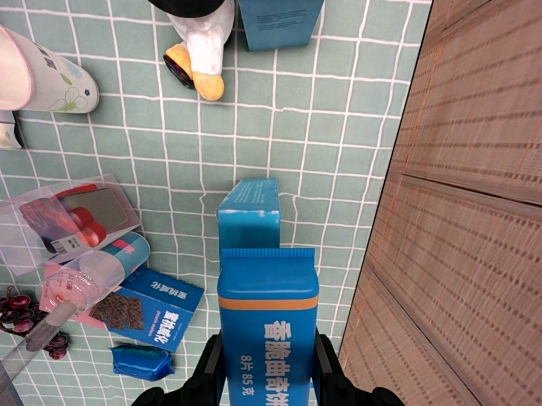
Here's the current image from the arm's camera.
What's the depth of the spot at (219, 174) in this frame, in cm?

Looks like 27 cm.

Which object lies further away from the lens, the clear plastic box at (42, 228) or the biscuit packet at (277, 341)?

The clear plastic box is deeper.

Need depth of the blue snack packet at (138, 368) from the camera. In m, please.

Its depth is about 0.34 m.

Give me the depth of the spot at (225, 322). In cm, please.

Around 9 cm.

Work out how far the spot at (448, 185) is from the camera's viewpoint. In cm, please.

About 57 cm.

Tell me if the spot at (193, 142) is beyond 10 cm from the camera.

Yep

